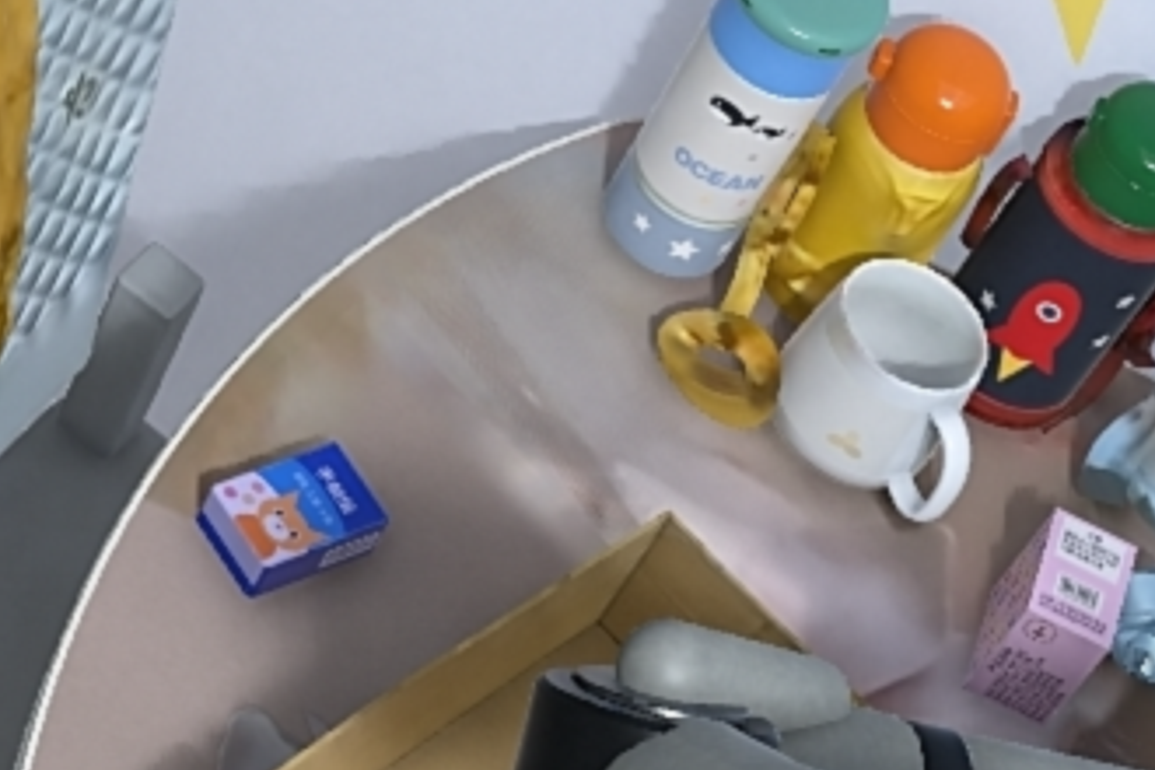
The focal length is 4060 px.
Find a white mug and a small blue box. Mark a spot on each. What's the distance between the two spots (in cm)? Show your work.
White mug: pixel (848, 365), depth ≈ 193.2 cm
Small blue box: pixel (295, 516), depth ≈ 182.4 cm
Offset across the image ≈ 26.8 cm
Depth offset = 193.2 − 182.4 = 10.8 cm
Distance = √(offset across the image² + depth offset²) = √(26.8² + 10.8²) = 28.9 cm
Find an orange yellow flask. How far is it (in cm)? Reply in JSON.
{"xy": [862, 183], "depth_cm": 196.3}
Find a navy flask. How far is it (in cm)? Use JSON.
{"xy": [1072, 320], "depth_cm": 197.9}
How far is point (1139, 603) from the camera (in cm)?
194.5
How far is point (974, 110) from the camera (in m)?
1.93
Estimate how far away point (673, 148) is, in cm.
196.8
